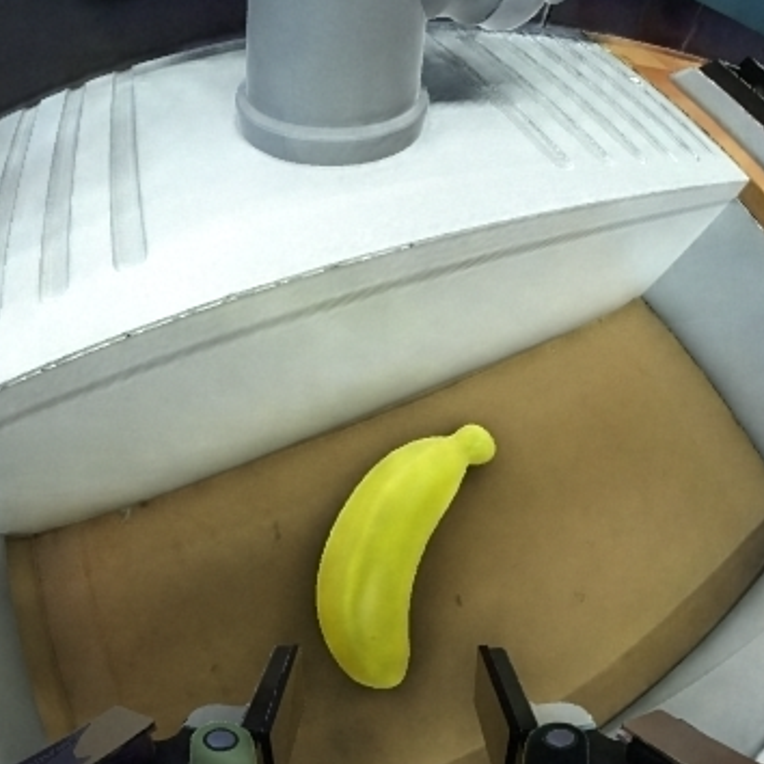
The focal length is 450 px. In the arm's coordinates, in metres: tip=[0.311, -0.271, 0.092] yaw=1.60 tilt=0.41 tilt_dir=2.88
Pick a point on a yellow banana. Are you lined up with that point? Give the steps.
Yellow banana: pixel (359, 538)
Spot straight below the gripper: (387, 674)
Error right in the picture ≈ -0.009 m
Error up in the picture ≈ 0.040 m
Picture right, in the arm's axes = (cos(yaw), sin(yaw)) = (cos(1.60), sin(1.60)) = (-0.029, 1.000)
Picture up, in the arm's axes = (-sin(yaw), cos(yaw)) = (-1.000, -0.029)
Move = error right × picture right + error up × picture up = -0.009 × (-0.029, 1.000) + 0.040 × (-1.000, -0.029) = (-0.040, -0.010) m
Goal = tip + move = (0.311, -0.271) + (-0.040, -0.010) = (0.271, -0.281) m
Distance to move = √((-0.040)² + (-0.010)²) = 0.041 m
Lined up (within 0.02 m)? 0.041 ≥ 0.02, so no
